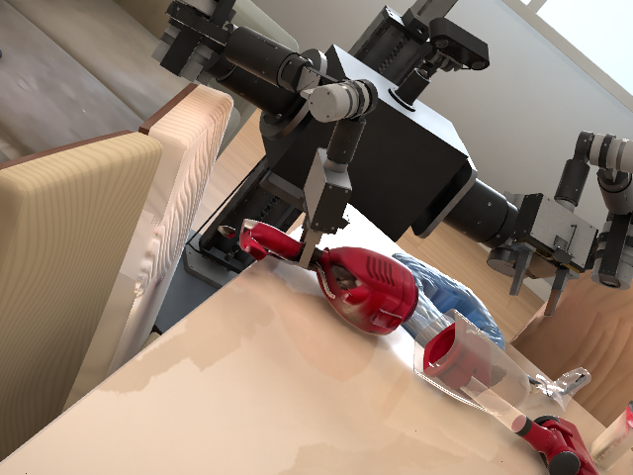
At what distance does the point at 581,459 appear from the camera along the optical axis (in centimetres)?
233.5

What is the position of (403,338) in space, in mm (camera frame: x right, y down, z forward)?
(152, 178, 2390)

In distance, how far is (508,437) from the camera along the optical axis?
92.70 inches

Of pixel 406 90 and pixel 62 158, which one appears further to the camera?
pixel 406 90

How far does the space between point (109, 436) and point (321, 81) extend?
2.534ft

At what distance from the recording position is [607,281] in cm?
263.2

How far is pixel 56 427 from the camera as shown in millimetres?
1527

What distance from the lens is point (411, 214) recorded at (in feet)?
9.378

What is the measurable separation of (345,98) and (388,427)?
0.505 m

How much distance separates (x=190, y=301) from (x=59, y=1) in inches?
44.21

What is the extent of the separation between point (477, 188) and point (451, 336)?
2.108ft

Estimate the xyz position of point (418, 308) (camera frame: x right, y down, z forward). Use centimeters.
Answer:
(18.3, 12.7, 244.3)

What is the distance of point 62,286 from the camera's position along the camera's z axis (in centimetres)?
174.3

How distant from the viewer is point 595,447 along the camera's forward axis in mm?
2546

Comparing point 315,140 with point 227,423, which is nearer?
point 227,423

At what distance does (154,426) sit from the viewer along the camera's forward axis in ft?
5.447
